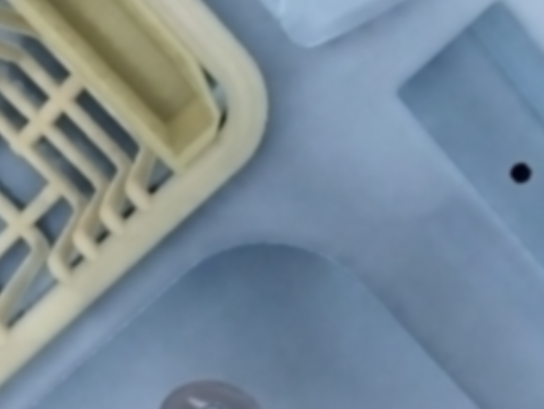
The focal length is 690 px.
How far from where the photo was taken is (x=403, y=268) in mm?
156

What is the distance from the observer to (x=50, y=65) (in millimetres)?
195

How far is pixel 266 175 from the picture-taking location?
0.492 feet

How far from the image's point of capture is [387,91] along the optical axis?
14.6 cm

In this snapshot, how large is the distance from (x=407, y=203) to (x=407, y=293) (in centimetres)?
2.1

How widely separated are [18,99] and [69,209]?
0.04 meters

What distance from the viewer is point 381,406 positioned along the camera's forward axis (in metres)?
0.23

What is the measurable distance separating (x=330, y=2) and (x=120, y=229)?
0.06 m

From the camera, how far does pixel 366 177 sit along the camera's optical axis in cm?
15.1

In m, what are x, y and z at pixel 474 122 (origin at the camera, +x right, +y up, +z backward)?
(0.052, 0.021, -0.186)

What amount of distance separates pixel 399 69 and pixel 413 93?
0.134 ft

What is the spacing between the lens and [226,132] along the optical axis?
140mm

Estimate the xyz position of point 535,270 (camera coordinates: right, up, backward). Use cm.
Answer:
(5.8, -1.5, -15.8)

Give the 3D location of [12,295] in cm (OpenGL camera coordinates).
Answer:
(-6.4, -2.3, -16.4)

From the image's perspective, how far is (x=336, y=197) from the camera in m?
0.15

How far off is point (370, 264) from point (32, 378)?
8.5cm

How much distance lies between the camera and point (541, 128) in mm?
187
